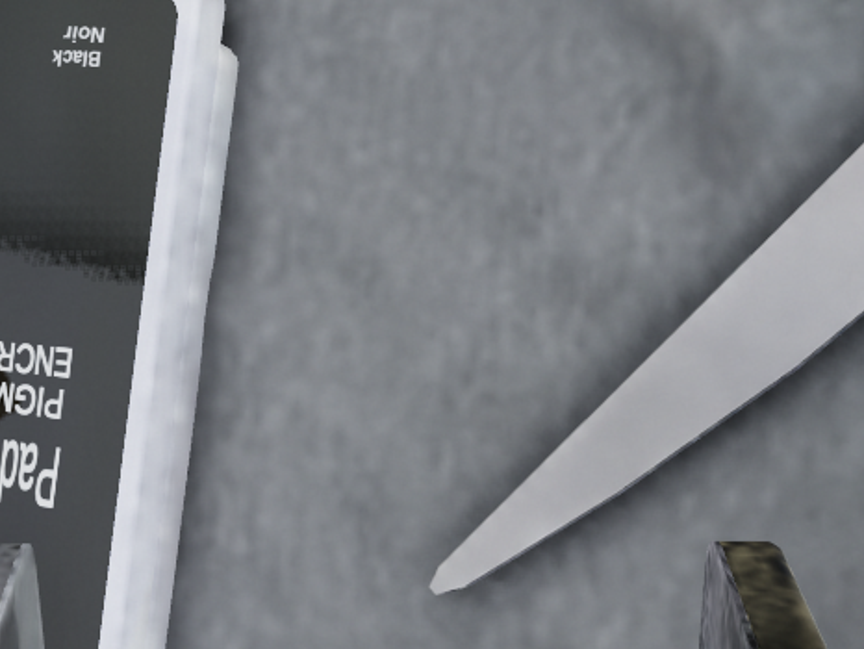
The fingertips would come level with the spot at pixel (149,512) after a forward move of 7 cm.
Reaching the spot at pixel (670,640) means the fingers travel 4 cm to the right, 3 cm down and 5 cm forward.
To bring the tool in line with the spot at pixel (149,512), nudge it left.
